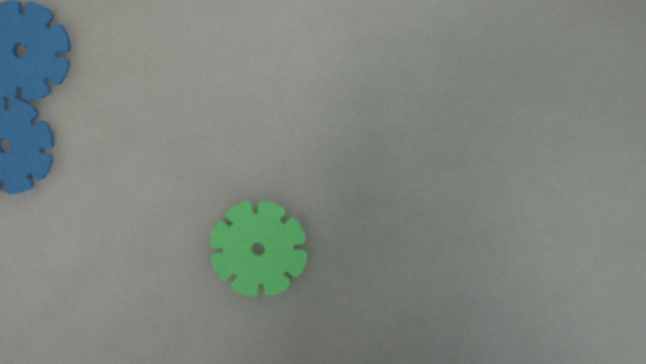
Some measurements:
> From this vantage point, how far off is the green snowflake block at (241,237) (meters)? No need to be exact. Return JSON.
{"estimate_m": 0.22}
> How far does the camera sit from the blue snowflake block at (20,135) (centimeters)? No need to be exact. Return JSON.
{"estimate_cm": 23}
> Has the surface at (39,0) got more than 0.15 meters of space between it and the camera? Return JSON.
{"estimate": true}
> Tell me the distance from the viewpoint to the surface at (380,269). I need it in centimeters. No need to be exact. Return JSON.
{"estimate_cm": 22}
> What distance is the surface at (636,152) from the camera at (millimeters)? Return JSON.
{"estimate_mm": 207}
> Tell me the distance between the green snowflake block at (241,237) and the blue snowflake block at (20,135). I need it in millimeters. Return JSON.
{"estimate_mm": 82}
